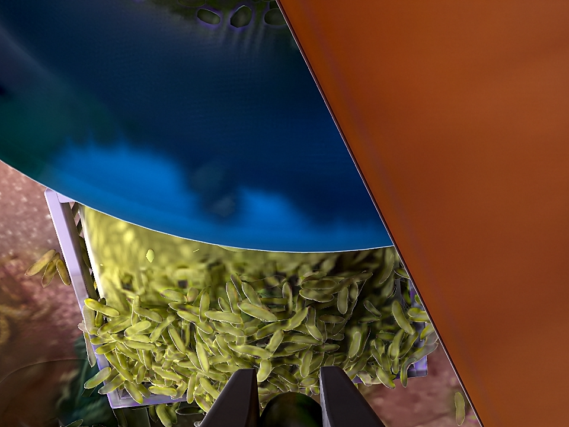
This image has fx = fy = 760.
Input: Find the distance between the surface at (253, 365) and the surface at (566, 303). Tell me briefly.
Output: distance from the surface at (253, 365) to the surface at (566, 303) is roughly 678mm
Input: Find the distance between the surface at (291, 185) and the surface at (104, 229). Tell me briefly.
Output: distance from the surface at (291, 185) to the surface at (104, 229) is roughly 502mm
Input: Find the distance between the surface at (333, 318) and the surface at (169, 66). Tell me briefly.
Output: distance from the surface at (333, 318) to the surface at (169, 66) is roughly 476mm
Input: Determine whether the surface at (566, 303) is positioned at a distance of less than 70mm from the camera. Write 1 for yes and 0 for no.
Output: 0
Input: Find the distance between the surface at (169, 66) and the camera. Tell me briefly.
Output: The surface at (169, 66) is at a depth of 370mm.
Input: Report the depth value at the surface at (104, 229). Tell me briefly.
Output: The surface at (104, 229) is at a depth of 807mm.
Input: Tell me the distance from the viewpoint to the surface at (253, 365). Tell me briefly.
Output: Along the camera's viewing axis, the surface at (253, 365) is 814mm out.
